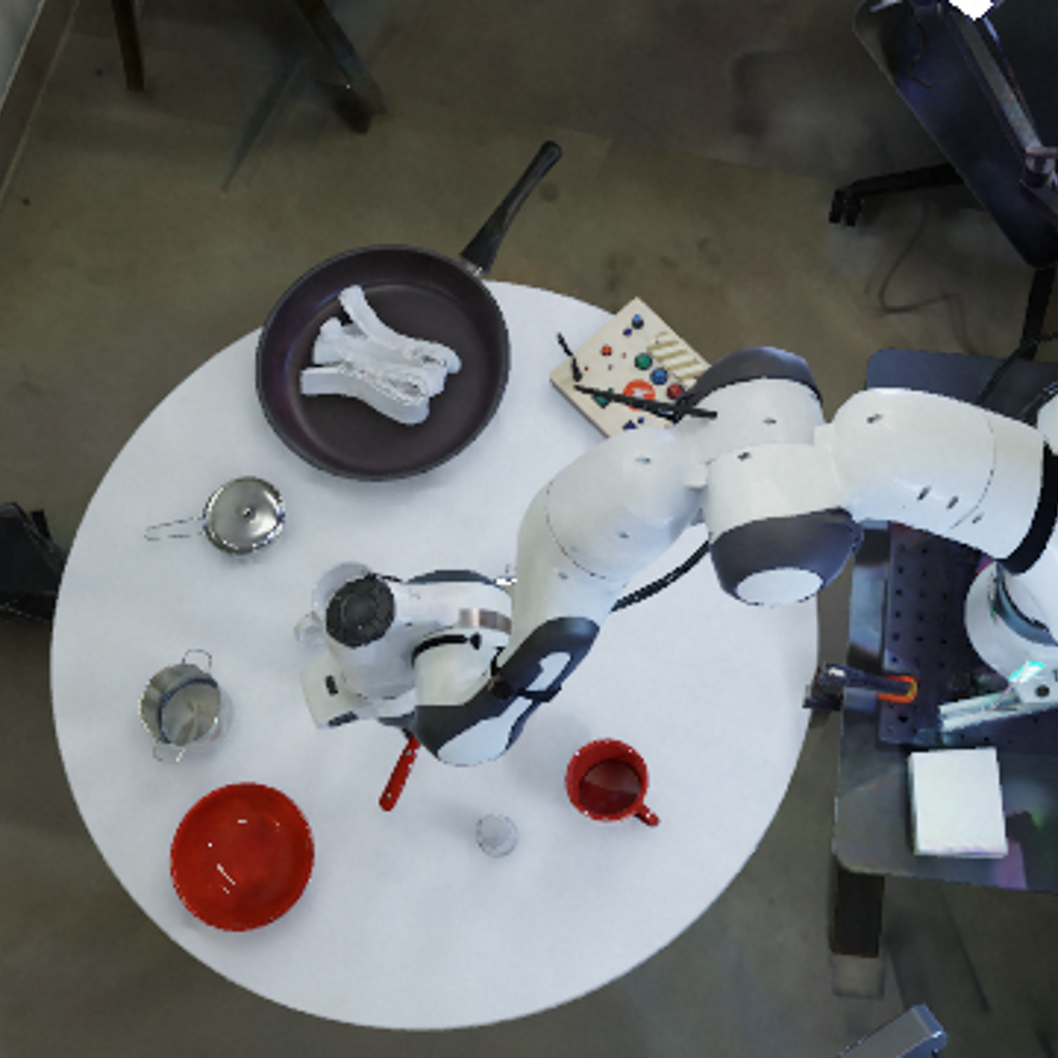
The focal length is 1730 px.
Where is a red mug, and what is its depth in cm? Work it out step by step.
Pixel: (615, 786)
Opposite edges: (597, 740), (617, 825)
Apparent size = √((617 - 597)² + (825 - 740)²) = 87 px
Actual size ≈ 10.1 cm
Depth = focal length × actual size / apparent size = 1730 × 10.1 / 87 = 200.8 cm
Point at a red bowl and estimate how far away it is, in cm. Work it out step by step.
Pixel: (236, 839)
Opposite edges: (242, 781), (242, 931)
Apparent size = 931 - 781 = 150 px
Actual size ≈ 16.5 cm
Depth = focal length × actual size / apparent size = 1730 × 16.5 / 150 = 190.3 cm
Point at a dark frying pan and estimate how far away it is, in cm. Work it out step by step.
Pixel: (398, 277)
Opposite edges: (392, 244), (488, 422)
Apparent size = √((488 - 392)² + (422 - 244)²) = 202 px
Actual size ≈ 25.6 cm
Depth = focal length × actual size / apparent size = 1730 × 25.6 / 202 = 219.2 cm
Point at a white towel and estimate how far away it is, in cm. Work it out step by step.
Pixel: (354, 362)
Opposite edges: (320, 332), (427, 402)
Apparent size = √((427 - 320)² + (402 - 332)²) = 128 px
Actual size ≈ 15.7 cm
Depth = focal length × actual size / apparent size = 1730 × 15.7 / 128 = 212.2 cm
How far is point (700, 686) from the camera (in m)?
2.012
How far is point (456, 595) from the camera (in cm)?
163.3
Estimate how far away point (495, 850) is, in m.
1.934
